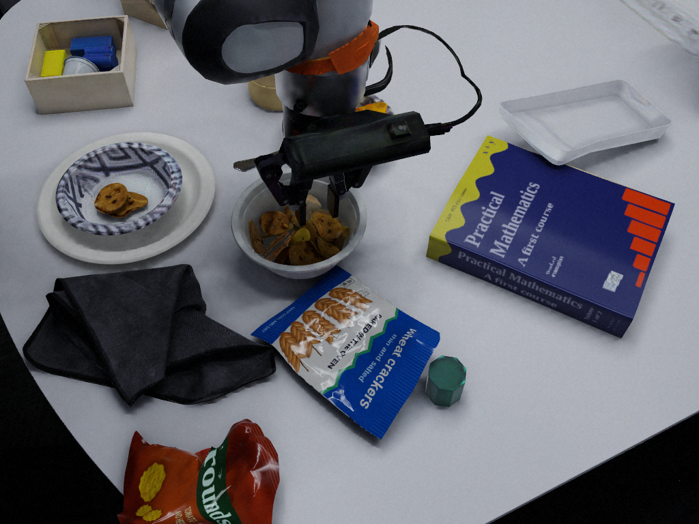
Would the green block at (446, 389) be farther from the viewpoint than point (192, 82)? Write 1 for yes and 0 for no.
Answer:
0
Please give distance of the blue book at (596, 245) from the brown snack at (336, 233).
Answer:
Roughly 29.8 cm.
Under 40 cm from the camera, the brown snack at (336, 233)? Write 1 for yes and 0 for no.
Answer:
0
What is the distance between the camera and point (242, 209)?
Answer:
Roughly 82.8 cm.
Give the 3D distance separating the plastic tray at (569, 123) and the green block at (446, 389).
Answer:
Roughly 44.1 cm.
Which of the blue book at (596, 245) or the plastic tray at (569, 123) is the shorter distance from the camera?
Answer:
The blue book.
